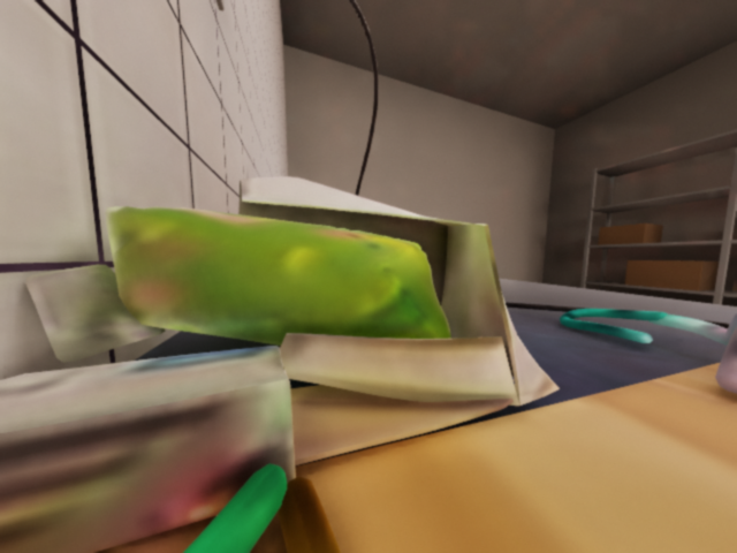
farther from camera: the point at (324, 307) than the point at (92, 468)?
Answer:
Yes.
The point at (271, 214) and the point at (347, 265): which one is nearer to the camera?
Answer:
The point at (347, 265).
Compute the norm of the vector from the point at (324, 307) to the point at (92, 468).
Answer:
5.7 centimetres.
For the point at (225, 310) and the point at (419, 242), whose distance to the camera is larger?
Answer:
The point at (419, 242).
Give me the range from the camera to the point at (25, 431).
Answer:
3.2 centimetres.
